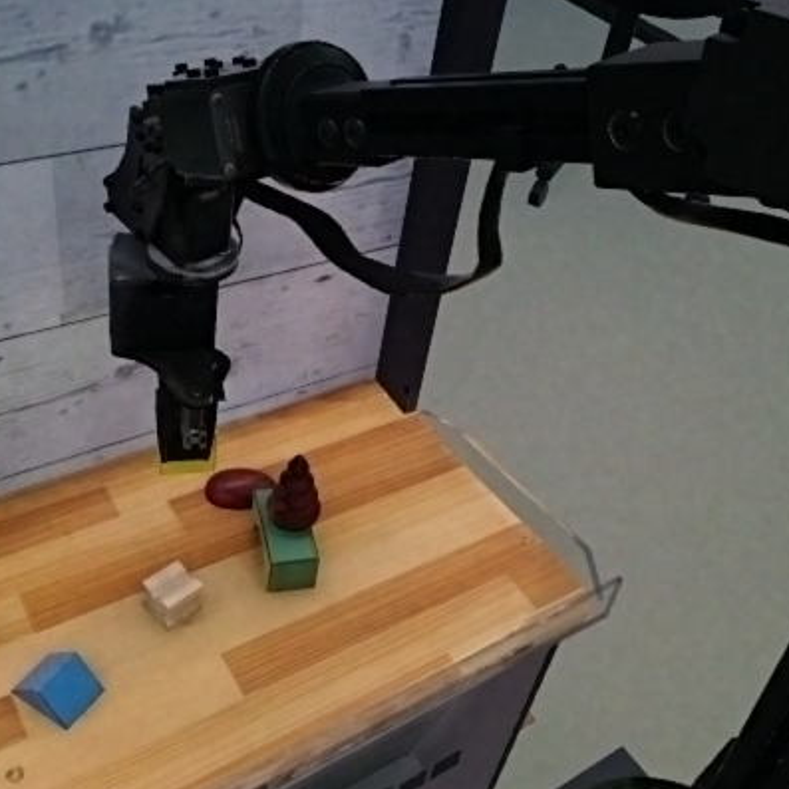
object width the beige cross-shaped block located at (163, 595): 34 millimetres.
the dark red toy tree located at (297, 501) width: 33 millimetres.
depth of the dark red toy tree located at (297, 501): 564 millimetres.
distance the green arch block located at (285, 563) to the dark red toy tree located at (297, 501): 36 millimetres.
